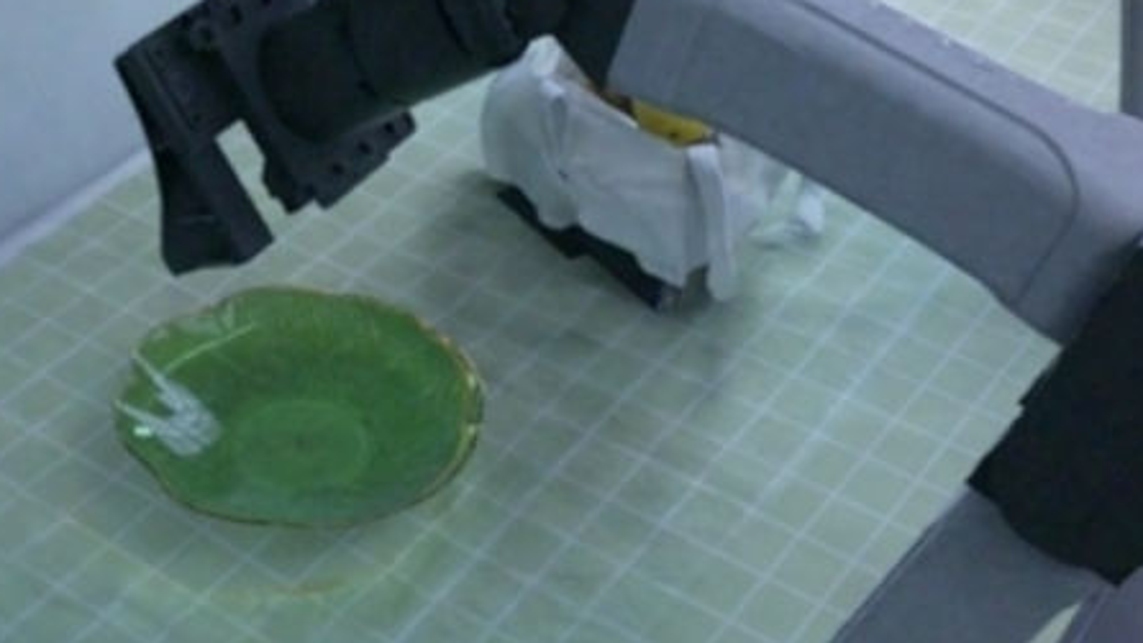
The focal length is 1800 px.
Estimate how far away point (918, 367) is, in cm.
123.6
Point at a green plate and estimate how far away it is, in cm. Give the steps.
Pixel: (293, 352)
Edge pixels: (123, 385), (481, 430)
Apparent size = √((481 - 123)² + (430 - 385)²) = 361 px
Actual size ≈ 22.7 cm
Distance = focal length · actual size / apparent size = 1800 · 22.7 / 361 = 113.2 cm
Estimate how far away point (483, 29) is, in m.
0.64
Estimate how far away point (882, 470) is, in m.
1.16
